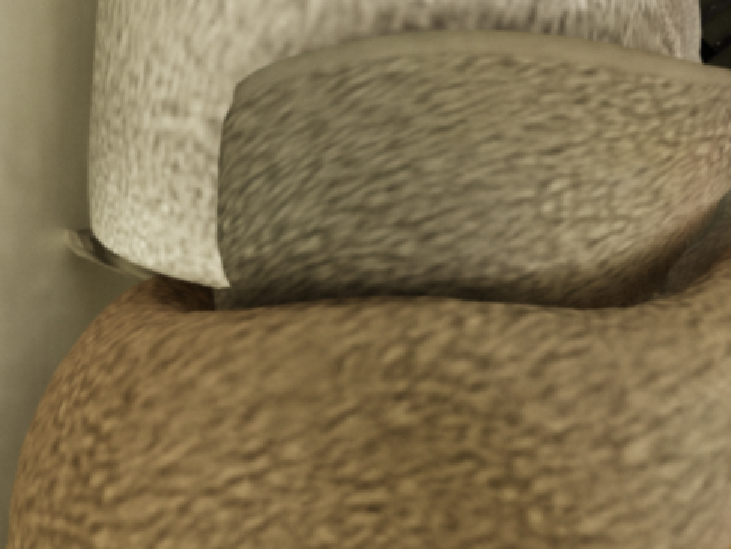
The 3D distance between the point at x=677, y=361 and the point at x=424, y=242 comes to 4cm.
The camera depth at the point at x=677, y=361 is 13cm.
The point at x=630, y=524 has a depth from the camera of 13cm.
Going straight from the point at x=247, y=468 to the point at x=630, y=524 covers 5cm.
